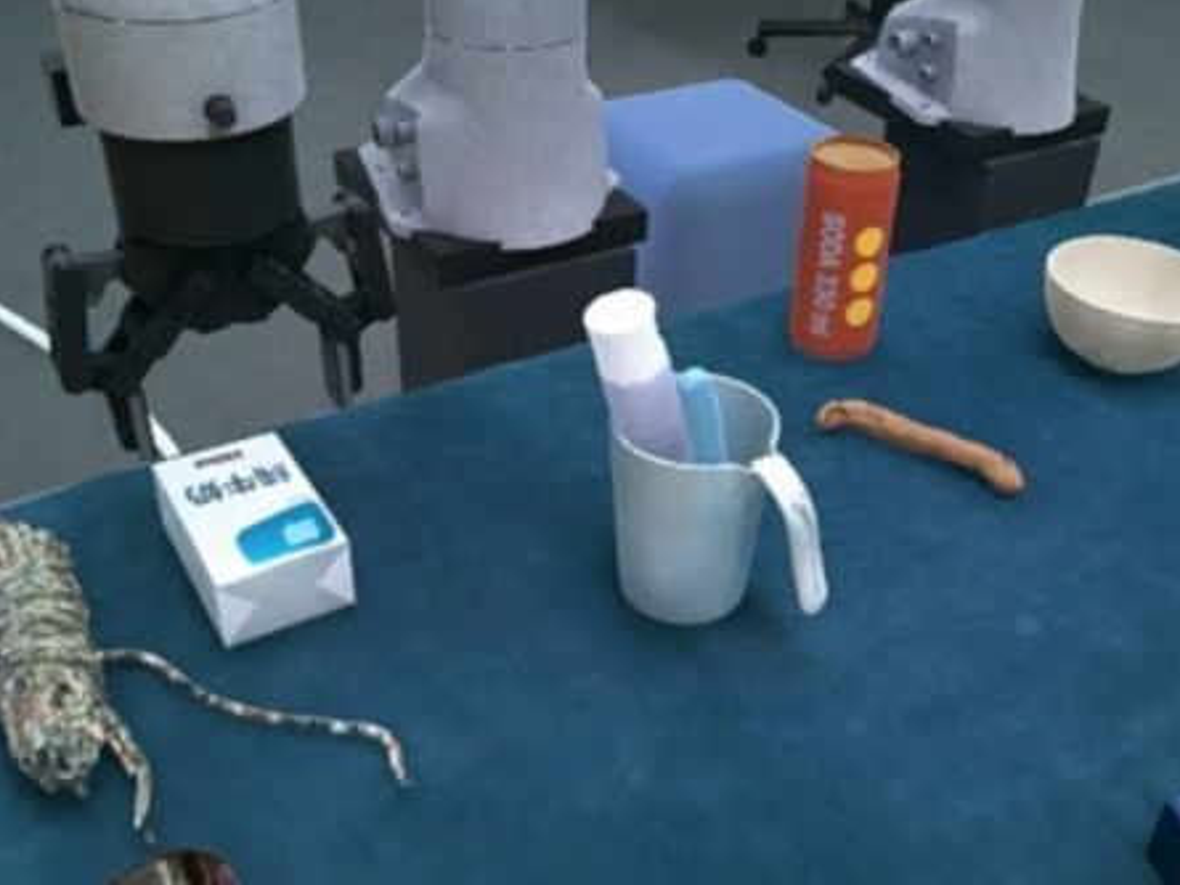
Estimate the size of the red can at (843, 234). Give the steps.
Physical span ≈ 14.5 cm
Edge pixels: (826, 360), (858, 135)
Span in the image = √((858 − 826)² + (360 − 135)²) = 227 px
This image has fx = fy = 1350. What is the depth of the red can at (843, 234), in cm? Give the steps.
Depth = focal length × physical span / span in the image = 1350 × 14.5 / 227 = 86.2 cm
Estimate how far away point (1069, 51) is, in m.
1.183
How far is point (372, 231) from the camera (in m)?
0.605
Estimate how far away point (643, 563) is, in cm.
64.9
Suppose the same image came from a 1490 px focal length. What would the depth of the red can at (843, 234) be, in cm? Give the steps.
Depth = focal length × physical span / span in the image = 1490 × 14.5 / 227 = 95.2 cm
